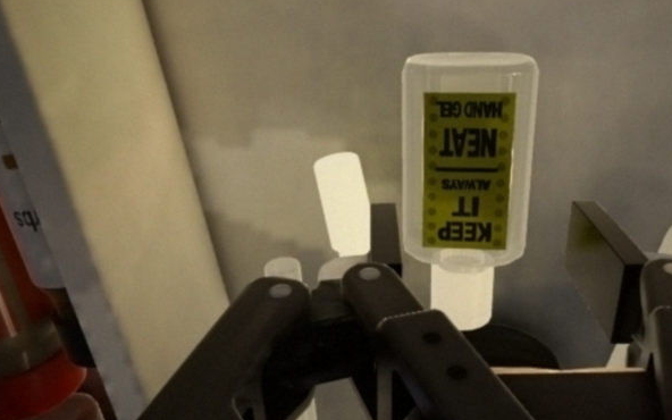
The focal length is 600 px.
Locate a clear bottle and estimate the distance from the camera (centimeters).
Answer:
(475, 189), 19.1 centimeters

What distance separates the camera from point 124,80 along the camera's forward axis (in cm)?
20.1

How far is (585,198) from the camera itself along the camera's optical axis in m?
0.218

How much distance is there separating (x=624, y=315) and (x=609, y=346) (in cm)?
11.8

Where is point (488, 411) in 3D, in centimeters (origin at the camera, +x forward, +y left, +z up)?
(8.3, -2.1, -2.8)

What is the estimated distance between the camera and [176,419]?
3.56 inches

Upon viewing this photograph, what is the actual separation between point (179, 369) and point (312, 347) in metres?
0.030

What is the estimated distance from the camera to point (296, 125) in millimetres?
226

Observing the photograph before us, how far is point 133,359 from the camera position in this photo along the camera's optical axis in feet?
0.622

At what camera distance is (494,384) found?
88 mm

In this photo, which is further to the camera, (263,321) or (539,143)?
(539,143)

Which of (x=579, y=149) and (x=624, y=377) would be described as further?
(x=579, y=149)

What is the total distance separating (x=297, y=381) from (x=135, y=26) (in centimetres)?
14.5

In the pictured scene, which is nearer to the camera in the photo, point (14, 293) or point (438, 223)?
point (438, 223)

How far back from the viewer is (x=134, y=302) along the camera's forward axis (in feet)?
0.633

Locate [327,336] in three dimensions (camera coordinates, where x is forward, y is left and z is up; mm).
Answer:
(122, 2, -26)

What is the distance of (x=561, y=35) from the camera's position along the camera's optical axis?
7.79 inches

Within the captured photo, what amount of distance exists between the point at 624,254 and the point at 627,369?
4.1 centimetres
